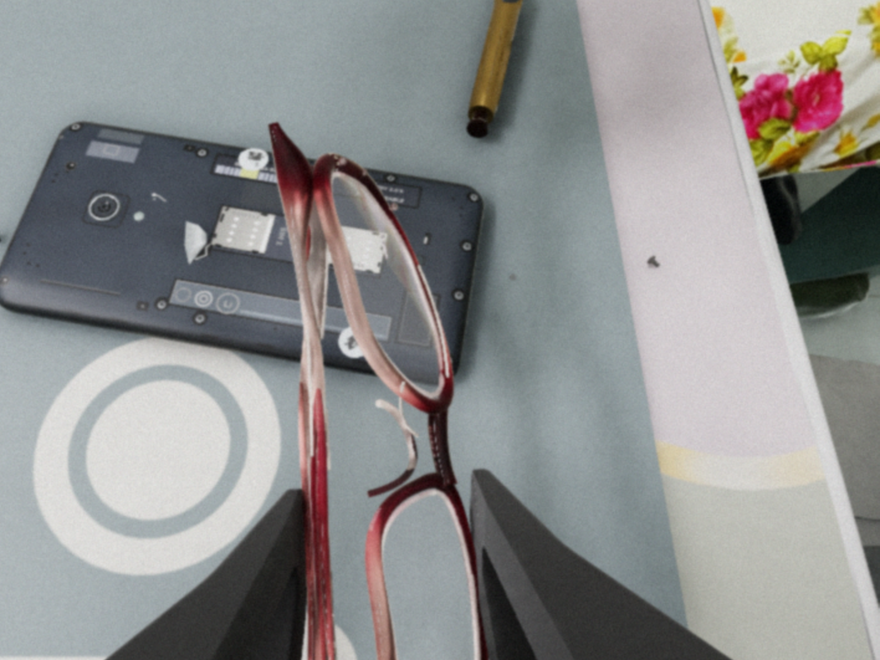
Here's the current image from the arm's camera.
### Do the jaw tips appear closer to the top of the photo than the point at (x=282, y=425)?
no

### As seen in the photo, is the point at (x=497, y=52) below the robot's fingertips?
no

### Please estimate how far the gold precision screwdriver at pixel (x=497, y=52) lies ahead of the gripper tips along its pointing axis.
around 6.4 inches

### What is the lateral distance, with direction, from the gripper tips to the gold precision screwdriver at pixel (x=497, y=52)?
right: 1.7 inches

